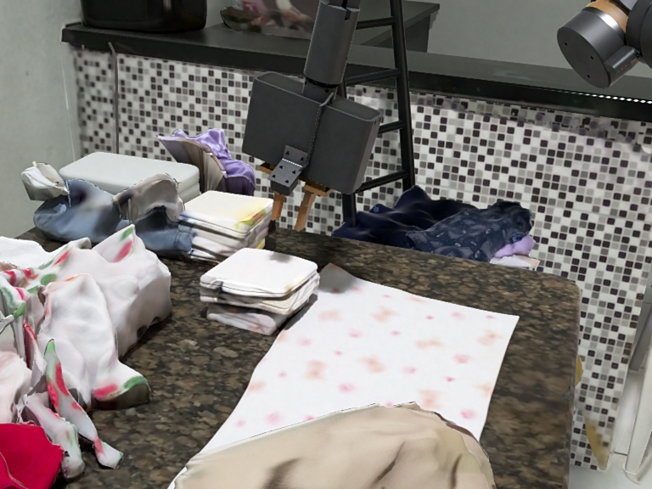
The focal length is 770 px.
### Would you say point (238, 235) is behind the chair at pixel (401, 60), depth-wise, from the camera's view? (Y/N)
N

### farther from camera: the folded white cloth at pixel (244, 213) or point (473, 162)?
point (473, 162)

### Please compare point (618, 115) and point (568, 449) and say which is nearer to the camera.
point (568, 449)

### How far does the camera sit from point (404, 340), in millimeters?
870

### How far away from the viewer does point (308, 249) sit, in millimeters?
1093

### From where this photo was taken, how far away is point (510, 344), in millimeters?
880

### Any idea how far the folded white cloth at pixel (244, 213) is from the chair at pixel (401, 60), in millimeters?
559

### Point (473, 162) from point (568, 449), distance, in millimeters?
1028

